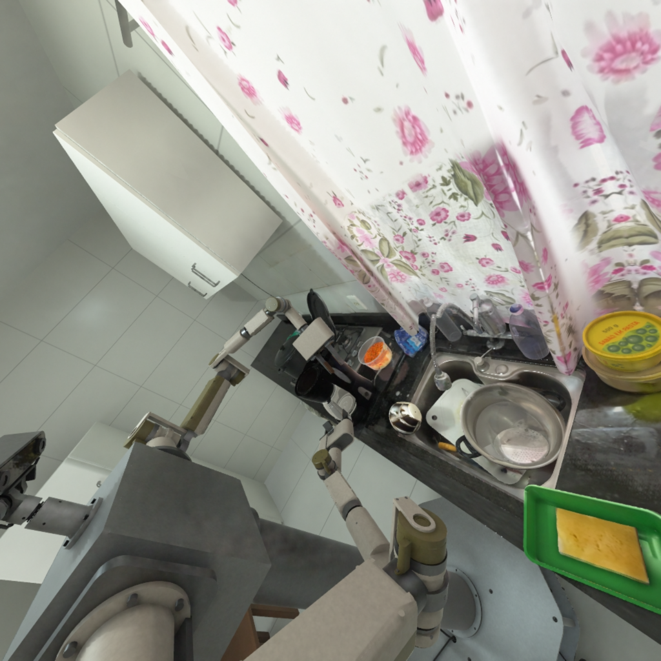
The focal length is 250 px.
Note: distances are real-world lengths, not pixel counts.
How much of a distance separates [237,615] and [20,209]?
2181 millimetres

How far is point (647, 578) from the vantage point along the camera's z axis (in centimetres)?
42.6

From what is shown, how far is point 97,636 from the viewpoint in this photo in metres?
0.273

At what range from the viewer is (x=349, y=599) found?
0.277 m

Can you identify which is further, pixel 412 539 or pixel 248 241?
pixel 248 241

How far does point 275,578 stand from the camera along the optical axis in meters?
0.510

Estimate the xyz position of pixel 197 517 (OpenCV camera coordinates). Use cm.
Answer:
(-23.1, 32.6, 43.6)

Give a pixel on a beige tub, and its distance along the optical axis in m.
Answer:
(647,385), 0.549 m

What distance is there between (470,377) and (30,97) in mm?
2205

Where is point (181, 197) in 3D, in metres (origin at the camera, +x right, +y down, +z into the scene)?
(-0.522, -0.463, 0.873)

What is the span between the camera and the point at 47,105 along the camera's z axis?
1.126 meters

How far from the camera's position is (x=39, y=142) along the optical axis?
47.82 inches

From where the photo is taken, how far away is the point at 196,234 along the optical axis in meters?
0.902

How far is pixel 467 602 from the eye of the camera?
89.9cm

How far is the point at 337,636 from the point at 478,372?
88.4cm

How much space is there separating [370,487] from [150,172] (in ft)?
7.288

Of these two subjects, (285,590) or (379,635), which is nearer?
(379,635)

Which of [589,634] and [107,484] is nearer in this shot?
[107,484]
